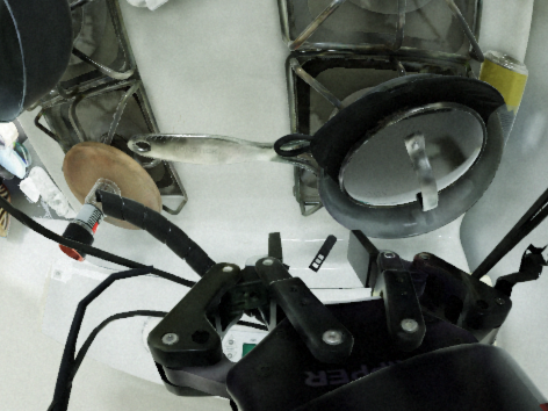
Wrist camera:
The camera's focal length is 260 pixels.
[INFO] closest between the frying pan seen at (477, 184) and the pan lid seen at (387, 150): The pan lid
[INFO] closest between point (311, 2) and the dark saucepan seen at (31, 16): The dark saucepan seen at (31, 16)
[INFO] closest between point (134, 113) and point (448, 317): Point (448, 317)
[INFO] closest between point (293, 294) and point (51, 31): Point (293, 294)
[INFO] camera range to point (93, 117): 32.5 centimetres
[INFO] viewer distance to point (264, 232): 43.2 centimetres
[INFO] spatial distance the frying pan seen at (477, 184) to the pan lid seen at (387, 150): 15.2 centimetres
